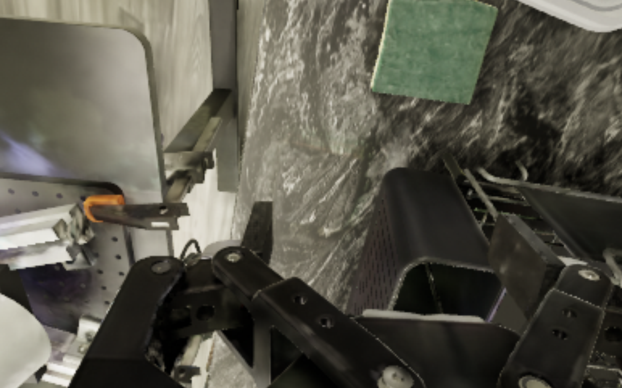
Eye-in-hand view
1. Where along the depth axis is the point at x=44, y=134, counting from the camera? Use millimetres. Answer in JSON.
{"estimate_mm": 405}
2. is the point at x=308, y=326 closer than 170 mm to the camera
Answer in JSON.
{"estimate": true}
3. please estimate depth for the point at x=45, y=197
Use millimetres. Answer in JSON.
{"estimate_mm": 426}
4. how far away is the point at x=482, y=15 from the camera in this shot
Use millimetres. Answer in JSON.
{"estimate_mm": 286}
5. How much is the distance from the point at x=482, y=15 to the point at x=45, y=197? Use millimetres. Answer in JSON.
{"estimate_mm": 444}
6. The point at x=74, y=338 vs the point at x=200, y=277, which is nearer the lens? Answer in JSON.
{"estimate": "point at x=200, y=277"}
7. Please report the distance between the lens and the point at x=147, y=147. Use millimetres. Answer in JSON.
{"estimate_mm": 408}
